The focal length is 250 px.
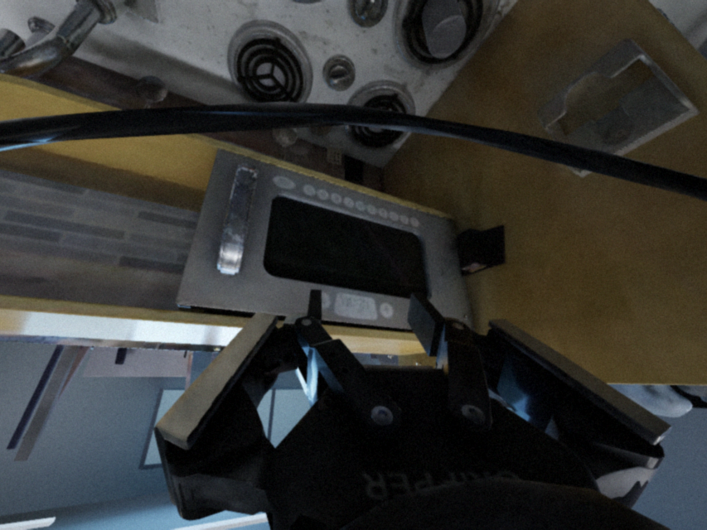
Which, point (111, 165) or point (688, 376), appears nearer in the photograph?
point (688, 376)

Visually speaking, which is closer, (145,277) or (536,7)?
(145,277)

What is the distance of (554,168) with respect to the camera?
0.274m

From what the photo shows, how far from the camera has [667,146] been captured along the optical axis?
8.16 inches

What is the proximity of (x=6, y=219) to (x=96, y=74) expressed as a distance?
285 millimetres

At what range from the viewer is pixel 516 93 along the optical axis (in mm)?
329

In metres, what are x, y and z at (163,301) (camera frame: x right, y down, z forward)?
(-0.229, 0.044, 0.288)

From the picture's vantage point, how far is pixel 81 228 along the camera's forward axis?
0.275m

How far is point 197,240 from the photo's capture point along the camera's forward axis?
0.206 meters

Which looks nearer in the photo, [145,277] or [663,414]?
[145,277]

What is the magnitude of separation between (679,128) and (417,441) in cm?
29.5

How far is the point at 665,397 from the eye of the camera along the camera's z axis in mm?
705

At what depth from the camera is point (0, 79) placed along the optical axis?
180 mm

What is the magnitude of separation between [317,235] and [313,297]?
0.462 ft

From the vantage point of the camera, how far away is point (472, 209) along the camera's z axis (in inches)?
14.08

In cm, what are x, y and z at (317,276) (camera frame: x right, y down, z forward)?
(-3.9, 1.2, 25.8)

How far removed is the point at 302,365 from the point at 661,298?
0.253 m

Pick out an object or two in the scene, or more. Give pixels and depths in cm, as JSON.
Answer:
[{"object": "grey cylinder", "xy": [447, 15], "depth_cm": 30.0}]
